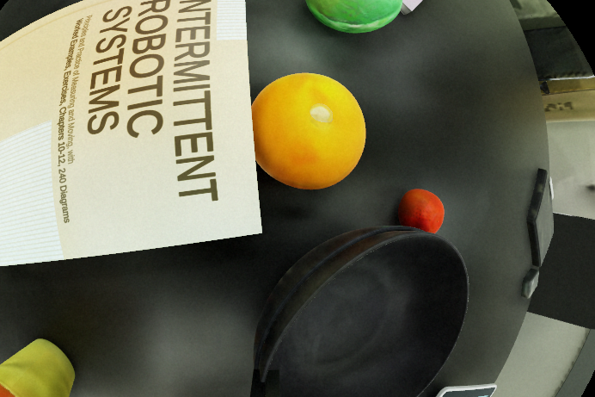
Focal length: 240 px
<question>In the gripper's own coordinates, how far up or down is the orange @ (291, 148) from its approach axis? Roughly is fine. Answer in a sentence.</question>
<answer>In the eye-in-hand camera, the up/down gap between the gripper's aim and the orange @ (291, 148) is 13 cm up.</answer>
<question>In the gripper's own coordinates, how far up or down is the white book @ (158, 65) from its approach axis? Roughly is fine. Answer in a sentence.</question>
<answer>In the eye-in-hand camera, the up/down gap between the gripper's aim and the white book @ (158, 65) is 18 cm up.</answer>
<question>Is the orange @ (291, 148) leftward or rightward of the gripper? Answer in a sentence.</question>
<answer>To reach the orange @ (291, 148), the hand has to go right.</answer>
